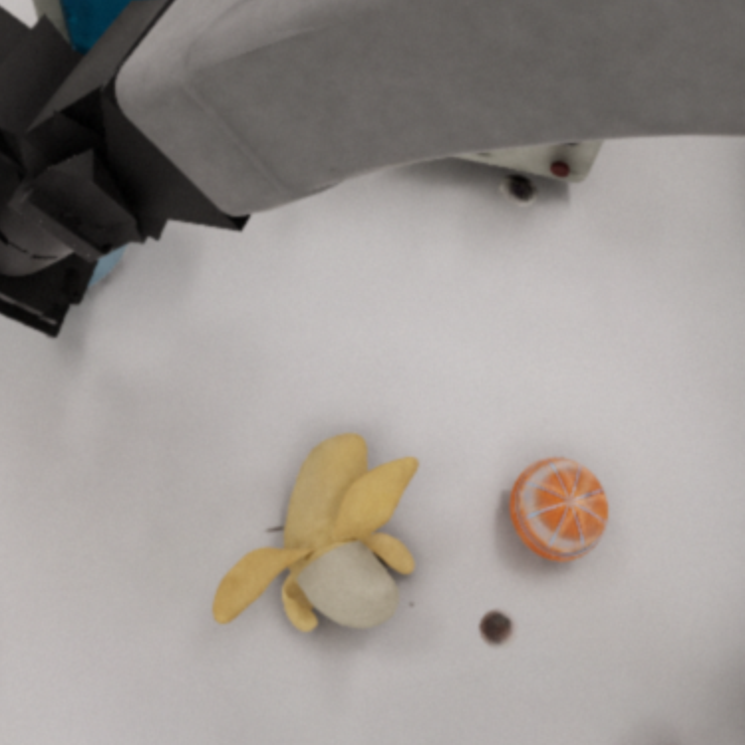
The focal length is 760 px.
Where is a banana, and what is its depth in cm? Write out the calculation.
Location: (342, 493)
Edges: (295, 625), (367, 457)
Size in pixels = sqrt((367 - 295)^2 + (625 - 457)^2) = 183 px
True size ≈ 9.9 cm
Distance = focal length * true size / size in pixels = 760 * 9.9 / 183 = 41.1 cm
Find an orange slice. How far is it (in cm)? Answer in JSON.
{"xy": [569, 529], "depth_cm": 38.7}
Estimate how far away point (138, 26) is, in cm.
19.8
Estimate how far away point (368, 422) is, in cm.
44.6
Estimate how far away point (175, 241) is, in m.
0.483
